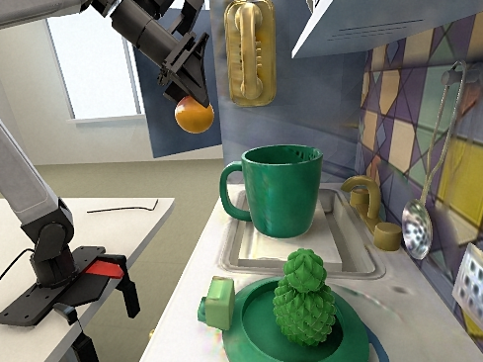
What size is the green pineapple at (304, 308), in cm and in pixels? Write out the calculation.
Real size ≈ 6.1 cm
Edge pixels: (295, 251), (310, 345)
Size in the image = √((310 - 295)² + (345 - 251)²) = 95 px
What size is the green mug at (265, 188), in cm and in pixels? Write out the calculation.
Real size ≈ 12.2 cm
Edge pixels: (219, 182), (317, 195)
Size in the image = √((317 - 219)² + (195 - 182)²) = 99 px
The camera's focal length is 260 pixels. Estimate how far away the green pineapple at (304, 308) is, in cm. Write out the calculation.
Depth = focal length · real size / size in the image = 260 · 6.1 / 95 = 16.7 cm
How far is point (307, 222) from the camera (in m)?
0.31
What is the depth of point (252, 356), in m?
0.17
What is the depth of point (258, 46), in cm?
39.1
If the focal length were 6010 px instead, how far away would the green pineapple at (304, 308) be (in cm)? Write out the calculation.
Depth = focal length · real size / size in the image = 6010 · 6.1 / 95 = 385.9 cm
